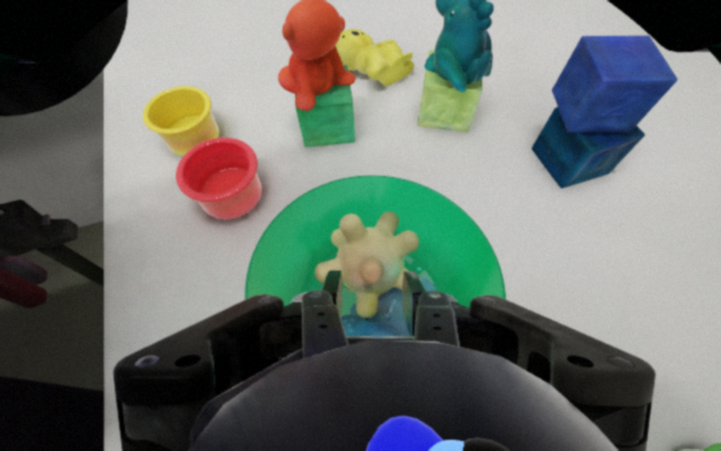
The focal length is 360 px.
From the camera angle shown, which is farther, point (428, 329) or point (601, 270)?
point (601, 270)

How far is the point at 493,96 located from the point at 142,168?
384 mm

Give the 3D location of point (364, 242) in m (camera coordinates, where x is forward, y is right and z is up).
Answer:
(0.235, 0.003, -0.011)

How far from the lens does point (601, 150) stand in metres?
0.299

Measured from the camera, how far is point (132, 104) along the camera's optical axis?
40.7 centimetres

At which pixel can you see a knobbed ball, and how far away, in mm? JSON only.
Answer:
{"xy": [379, 268], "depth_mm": 218}

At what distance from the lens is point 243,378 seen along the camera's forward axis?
0.123m

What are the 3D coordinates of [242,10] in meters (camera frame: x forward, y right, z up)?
(0.498, -0.163, 0.298)

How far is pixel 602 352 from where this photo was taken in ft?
0.311

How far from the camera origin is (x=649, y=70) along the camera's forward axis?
10.39 inches

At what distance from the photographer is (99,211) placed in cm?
101.4

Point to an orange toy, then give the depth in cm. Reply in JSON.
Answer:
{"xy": [321, 61], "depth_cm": 30.3}

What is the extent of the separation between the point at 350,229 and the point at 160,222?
20.3 cm

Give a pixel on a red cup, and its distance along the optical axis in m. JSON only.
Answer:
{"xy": [231, 195], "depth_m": 0.292}

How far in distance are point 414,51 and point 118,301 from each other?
1.361 ft

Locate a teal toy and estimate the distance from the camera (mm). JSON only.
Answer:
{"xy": [473, 56], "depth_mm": 314}

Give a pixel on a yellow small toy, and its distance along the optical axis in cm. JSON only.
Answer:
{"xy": [377, 60], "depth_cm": 38.6}

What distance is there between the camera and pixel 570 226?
1.055 ft

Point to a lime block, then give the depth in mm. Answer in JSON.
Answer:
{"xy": [441, 106], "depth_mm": 355}

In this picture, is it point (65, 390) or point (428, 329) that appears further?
point (65, 390)

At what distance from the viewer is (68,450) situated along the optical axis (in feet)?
1.153

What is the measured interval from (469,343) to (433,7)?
50.5cm

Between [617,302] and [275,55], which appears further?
[275,55]
